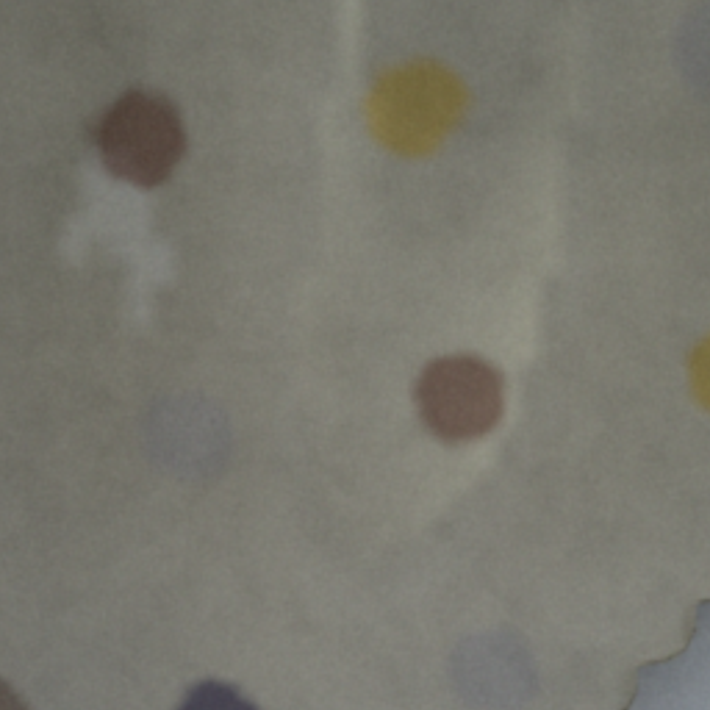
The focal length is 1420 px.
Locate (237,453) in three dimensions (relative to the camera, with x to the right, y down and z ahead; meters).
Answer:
(-0.016, 0.014, 0.197)

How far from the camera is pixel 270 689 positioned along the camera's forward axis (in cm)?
20.7

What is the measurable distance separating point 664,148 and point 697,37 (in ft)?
0.049

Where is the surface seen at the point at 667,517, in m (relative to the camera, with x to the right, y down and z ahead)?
(0.043, 0.022, 0.193)

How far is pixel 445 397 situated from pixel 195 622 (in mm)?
49

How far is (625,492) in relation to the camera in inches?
7.62

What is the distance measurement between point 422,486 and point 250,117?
55mm

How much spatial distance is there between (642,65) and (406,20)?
1.22 inches

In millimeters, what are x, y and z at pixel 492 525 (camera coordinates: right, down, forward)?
(19, 24, 197)

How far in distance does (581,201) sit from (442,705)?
7.5 cm

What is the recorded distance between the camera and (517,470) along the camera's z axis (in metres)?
0.195

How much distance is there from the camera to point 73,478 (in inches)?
8.02

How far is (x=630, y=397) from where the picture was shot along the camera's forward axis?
19.1 cm

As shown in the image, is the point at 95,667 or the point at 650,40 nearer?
the point at 650,40

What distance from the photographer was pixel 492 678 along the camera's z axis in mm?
202

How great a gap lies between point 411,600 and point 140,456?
0.043m

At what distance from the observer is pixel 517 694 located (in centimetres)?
20.2

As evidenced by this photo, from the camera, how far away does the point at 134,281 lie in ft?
0.637

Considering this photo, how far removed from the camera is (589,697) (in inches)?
7.89
